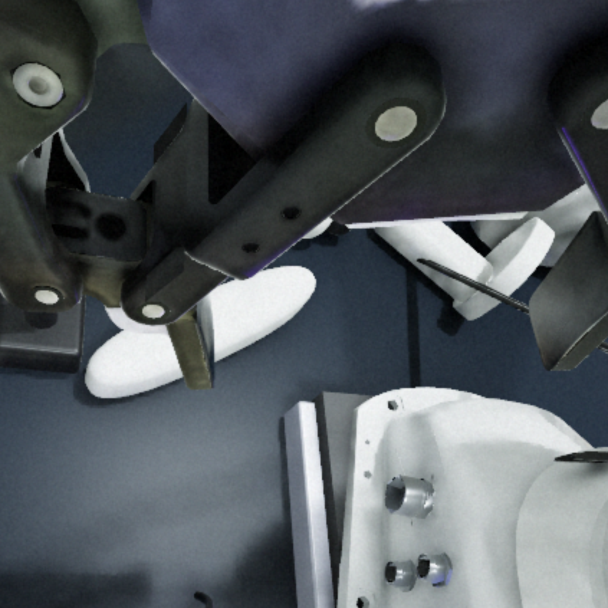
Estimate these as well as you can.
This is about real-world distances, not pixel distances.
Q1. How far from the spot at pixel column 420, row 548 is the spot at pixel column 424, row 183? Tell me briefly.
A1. Looks like 25.9 cm.

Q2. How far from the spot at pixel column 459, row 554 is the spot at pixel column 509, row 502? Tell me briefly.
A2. Looks like 3.5 cm.

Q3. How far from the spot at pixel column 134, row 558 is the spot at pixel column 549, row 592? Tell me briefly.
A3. Looks like 22.0 cm.

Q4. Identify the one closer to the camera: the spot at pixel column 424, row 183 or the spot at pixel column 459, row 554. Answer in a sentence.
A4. That's the spot at pixel column 424, row 183.

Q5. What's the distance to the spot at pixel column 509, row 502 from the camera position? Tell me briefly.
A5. 27.2 cm, roughly.

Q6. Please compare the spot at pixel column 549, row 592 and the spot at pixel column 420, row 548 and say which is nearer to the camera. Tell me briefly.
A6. Looks like the spot at pixel column 549, row 592.

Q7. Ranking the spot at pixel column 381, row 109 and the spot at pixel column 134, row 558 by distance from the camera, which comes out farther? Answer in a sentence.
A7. The spot at pixel column 134, row 558 lies farther out.

